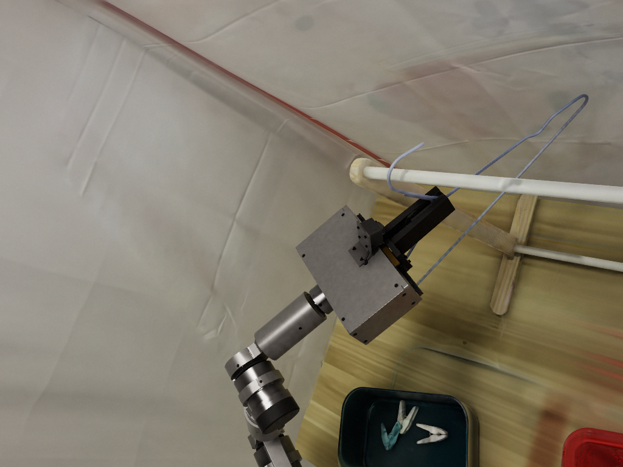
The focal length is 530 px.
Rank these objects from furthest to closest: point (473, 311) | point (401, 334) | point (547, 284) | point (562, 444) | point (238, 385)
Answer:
point (401, 334) → point (473, 311) → point (547, 284) → point (562, 444) → point (238, 385)

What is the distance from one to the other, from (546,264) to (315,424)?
1.793 feet

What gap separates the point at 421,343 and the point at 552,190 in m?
0.590

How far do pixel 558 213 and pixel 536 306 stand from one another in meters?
0.161

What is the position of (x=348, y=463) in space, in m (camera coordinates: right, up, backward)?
(0.066, -0.415, -0.962)

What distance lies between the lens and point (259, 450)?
0.836 m

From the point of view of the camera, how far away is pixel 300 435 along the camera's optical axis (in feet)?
3.609

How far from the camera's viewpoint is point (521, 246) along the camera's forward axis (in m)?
0.889

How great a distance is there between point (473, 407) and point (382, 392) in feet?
0.511

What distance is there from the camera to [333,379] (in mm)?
1086

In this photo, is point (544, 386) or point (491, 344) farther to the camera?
point (491, 344)

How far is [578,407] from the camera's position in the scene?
0.785 m

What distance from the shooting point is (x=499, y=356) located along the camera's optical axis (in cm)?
88.1

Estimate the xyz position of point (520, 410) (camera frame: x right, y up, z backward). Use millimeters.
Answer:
(328, -277, -835)

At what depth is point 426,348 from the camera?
971 mm

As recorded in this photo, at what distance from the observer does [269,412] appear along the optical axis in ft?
1.955

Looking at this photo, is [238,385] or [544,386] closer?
[238,385]
